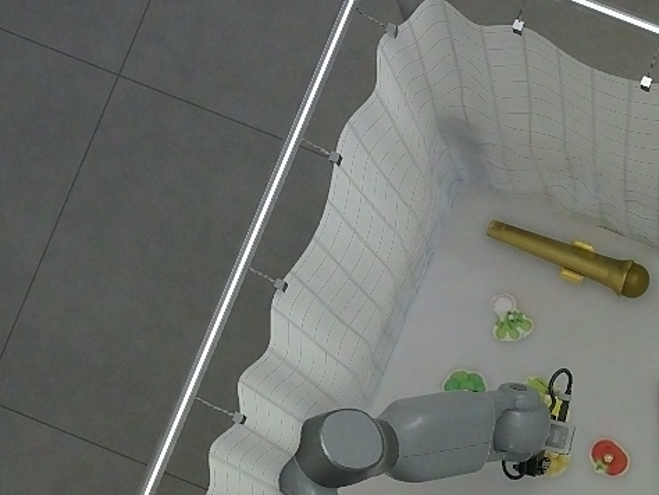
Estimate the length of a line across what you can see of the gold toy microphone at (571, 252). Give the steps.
Real span ≈ 22.1 cm
Endpoints: (507, 223), (647, 288)
Span in the image = sqrt((647 - 507)^2 + (288 - 223)^2) = 154 px
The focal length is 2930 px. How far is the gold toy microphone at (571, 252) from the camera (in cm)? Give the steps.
Depth = focal length * real span / span in the image = 2930 * 22.1 / 154 = 420.5 cm
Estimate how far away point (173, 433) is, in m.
3.187
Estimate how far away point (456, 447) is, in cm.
372.8
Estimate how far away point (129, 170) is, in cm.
500.4
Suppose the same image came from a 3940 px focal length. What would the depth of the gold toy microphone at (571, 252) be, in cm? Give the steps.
Depth = focal length * real span / span in the image = 3940 * 22.1 / 154 = 565.4 cm
